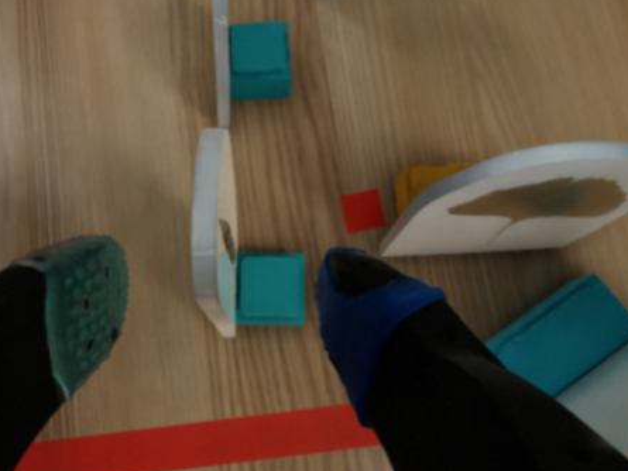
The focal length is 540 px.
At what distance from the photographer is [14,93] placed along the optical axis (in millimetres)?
281

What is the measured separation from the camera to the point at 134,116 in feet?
0.930

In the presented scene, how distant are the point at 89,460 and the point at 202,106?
0.187 metres

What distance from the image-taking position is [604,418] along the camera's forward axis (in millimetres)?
198

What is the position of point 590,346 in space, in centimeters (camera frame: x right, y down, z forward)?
(11.6, 4.8, 24.8)

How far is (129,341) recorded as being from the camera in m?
0.253

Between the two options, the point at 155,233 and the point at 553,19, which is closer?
the point at 155,233

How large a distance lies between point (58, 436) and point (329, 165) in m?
0.189

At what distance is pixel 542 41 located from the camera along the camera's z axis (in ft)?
1.030

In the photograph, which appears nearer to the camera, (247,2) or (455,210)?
(455,210)

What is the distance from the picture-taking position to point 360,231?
278 millimetres

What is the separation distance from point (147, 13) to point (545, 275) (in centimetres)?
25.1

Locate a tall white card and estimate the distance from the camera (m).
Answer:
(243, 294), 0.240 m

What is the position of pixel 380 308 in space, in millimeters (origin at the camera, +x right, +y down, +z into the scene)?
(10, 12, 88)

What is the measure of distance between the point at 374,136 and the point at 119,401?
185 mm

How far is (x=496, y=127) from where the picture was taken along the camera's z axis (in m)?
0.299

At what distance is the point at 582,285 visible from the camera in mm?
260

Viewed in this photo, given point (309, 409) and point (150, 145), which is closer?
point (309, 409)
